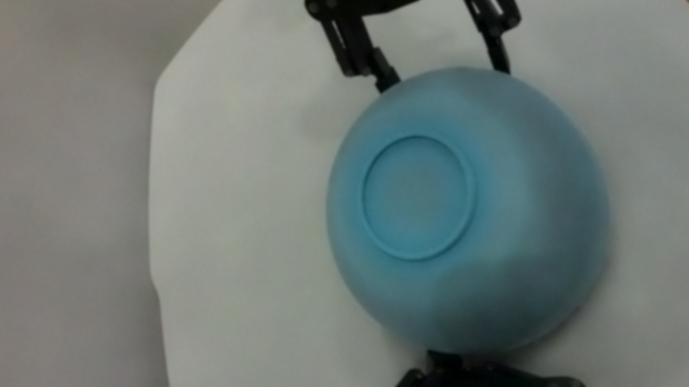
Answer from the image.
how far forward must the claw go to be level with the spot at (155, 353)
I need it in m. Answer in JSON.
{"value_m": 0.211}
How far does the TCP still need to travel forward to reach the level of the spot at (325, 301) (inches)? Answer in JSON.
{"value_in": 2.8}
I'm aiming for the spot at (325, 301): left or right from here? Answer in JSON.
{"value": "left"}
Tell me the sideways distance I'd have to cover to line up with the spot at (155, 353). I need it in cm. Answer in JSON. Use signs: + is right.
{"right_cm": -27.5}
